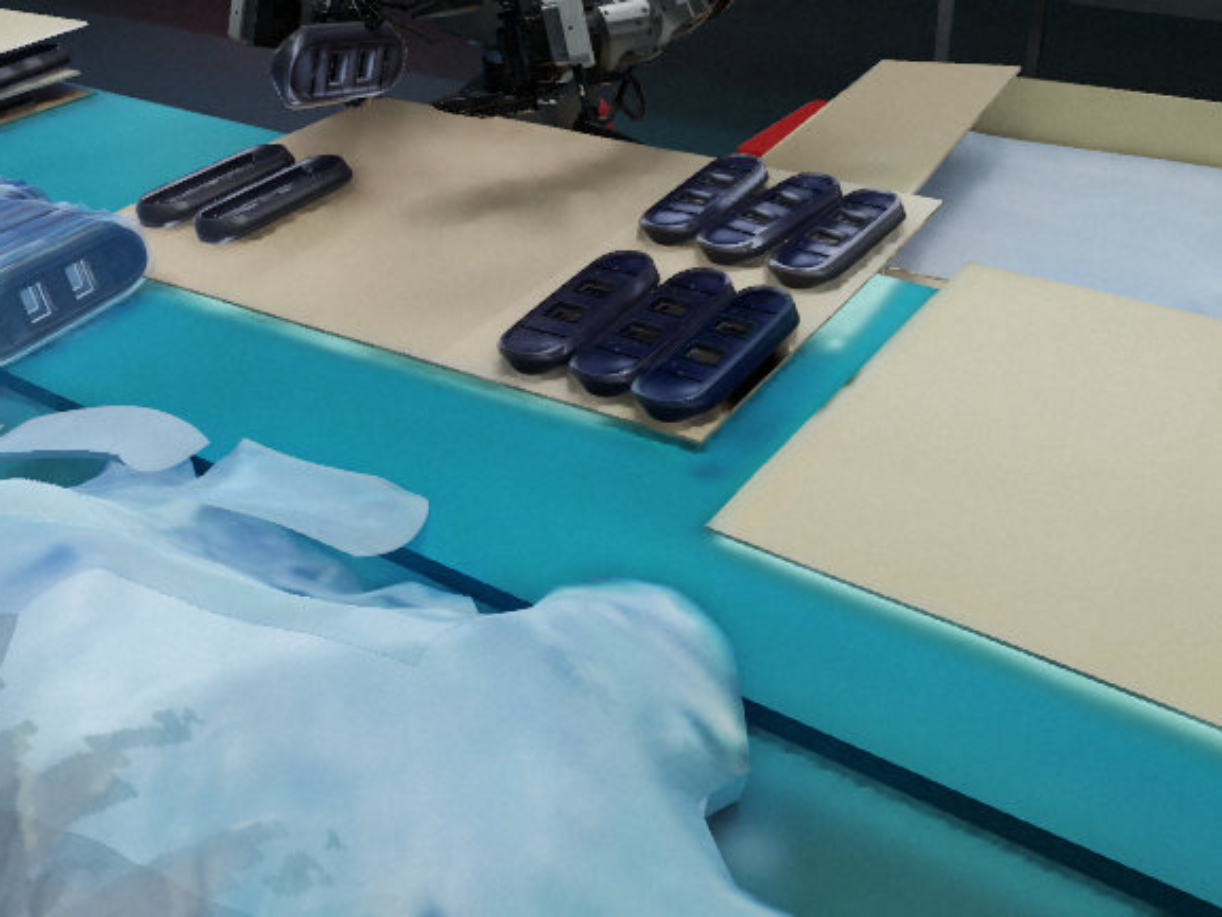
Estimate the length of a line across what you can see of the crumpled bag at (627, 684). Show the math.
Real size ≈ 13.4 cm
Endpoints: (441, 633), (744, 716)
Size in the image = sqrt((744 - 441)^2 + (716 - 633)^2) = 314 px
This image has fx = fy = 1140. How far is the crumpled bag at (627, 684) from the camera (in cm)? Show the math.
Distance from the camera = focal length * real size / size in the image = 1140 * 13.4 / 314 = 48.6 cm
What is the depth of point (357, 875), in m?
0.380
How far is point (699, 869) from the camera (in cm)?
42.8
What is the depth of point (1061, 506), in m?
0.611
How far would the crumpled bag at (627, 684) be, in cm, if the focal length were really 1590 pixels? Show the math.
Distance from the camera = focal length * real size / size in the image = 1590 * 13.4 / 314 = 67.9 cm
